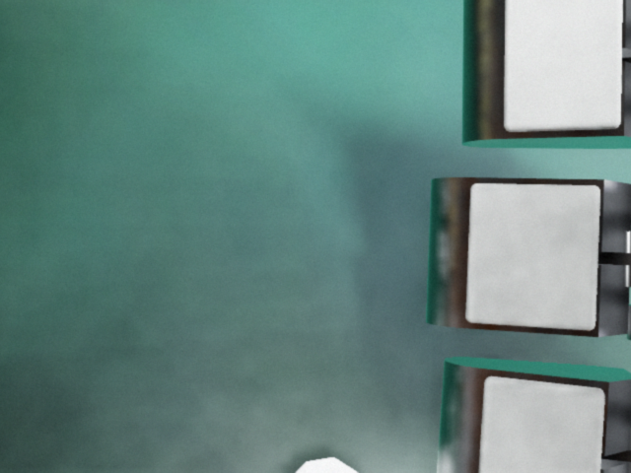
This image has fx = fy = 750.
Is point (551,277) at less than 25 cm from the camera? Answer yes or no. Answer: Yes
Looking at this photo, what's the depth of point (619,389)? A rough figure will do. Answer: 13 cm or so.
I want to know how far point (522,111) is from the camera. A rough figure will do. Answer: Around 13 cm.
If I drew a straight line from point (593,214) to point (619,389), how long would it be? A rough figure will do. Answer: About 3 cm, straight-line.
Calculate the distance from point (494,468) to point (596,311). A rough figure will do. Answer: Looks like 3 cm.
